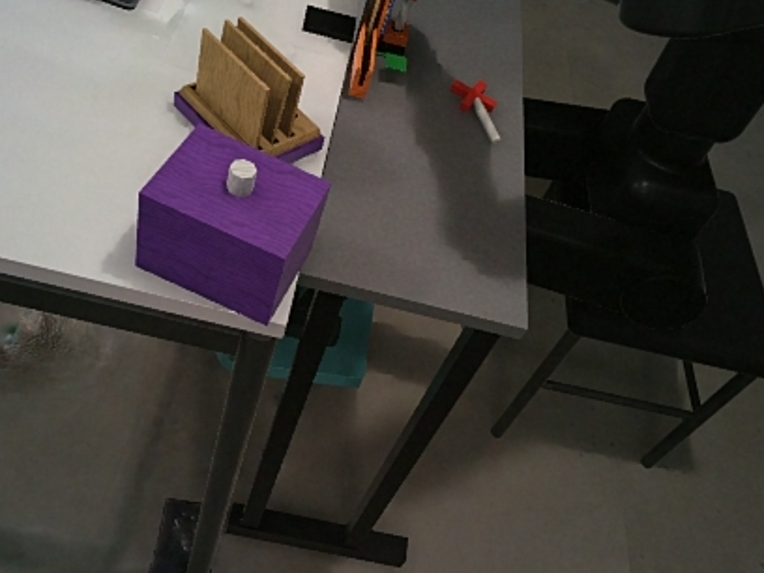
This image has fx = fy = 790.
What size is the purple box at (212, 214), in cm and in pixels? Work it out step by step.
Real size ≈ 17.0 cm
Edge pixels: (146, 184), (306, 258)
Apparent size = √((306 - 146)² + (258 - 184)²) = 176 px
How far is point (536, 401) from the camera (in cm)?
172.1
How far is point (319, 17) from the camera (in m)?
1.081
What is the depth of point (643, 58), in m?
2.790
